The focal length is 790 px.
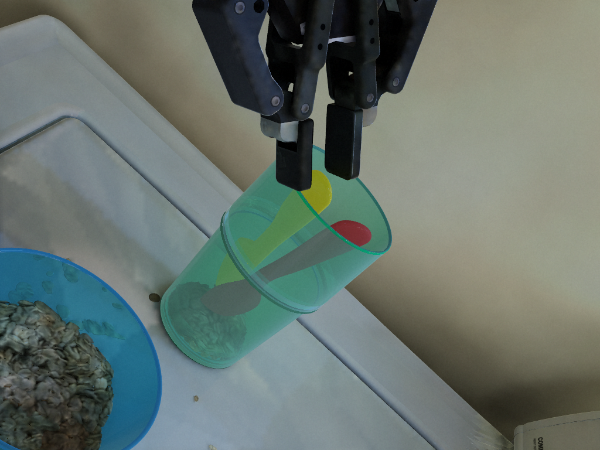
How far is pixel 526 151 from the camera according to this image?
67.5 centimetres

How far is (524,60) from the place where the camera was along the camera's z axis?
2.116ft

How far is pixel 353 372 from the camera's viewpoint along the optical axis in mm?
640

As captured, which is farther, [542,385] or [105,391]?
[542,385]

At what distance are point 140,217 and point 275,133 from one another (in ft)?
0.70

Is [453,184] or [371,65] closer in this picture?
[371,65]

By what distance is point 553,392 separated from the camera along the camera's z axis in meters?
0.76

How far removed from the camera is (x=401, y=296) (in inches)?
30.01

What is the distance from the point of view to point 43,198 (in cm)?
51.1

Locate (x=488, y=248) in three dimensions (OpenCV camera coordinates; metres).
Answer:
(0.172, 0.022, 0.720)

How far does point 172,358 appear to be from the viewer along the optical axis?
0.49 meters

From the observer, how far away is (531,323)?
74.0 cm

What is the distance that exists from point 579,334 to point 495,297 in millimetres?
83

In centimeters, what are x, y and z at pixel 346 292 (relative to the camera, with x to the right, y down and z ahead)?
(4.1, 5.9, 70.1)

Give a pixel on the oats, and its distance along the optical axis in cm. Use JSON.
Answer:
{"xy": [80, 361], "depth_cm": 41.5}

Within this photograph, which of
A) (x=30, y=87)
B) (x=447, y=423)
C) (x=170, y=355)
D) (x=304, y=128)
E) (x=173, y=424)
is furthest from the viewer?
(x=447, y=423)

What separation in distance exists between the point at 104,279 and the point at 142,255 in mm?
46

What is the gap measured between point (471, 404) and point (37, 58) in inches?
20.33
